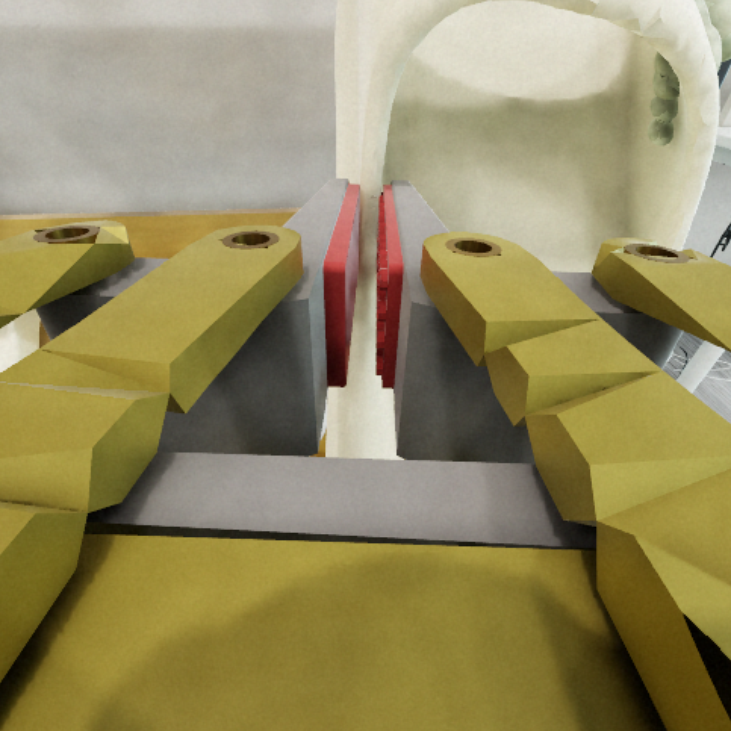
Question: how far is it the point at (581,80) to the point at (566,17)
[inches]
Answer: 0.9 in.

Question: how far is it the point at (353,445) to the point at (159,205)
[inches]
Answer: 19.1 in.

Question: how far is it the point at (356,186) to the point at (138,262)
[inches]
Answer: 2.4 in.

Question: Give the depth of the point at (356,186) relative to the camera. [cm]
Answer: 9.1 cm.

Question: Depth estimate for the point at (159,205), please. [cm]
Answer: 45.9 cm.

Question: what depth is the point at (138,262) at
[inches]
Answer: 1.8 in.

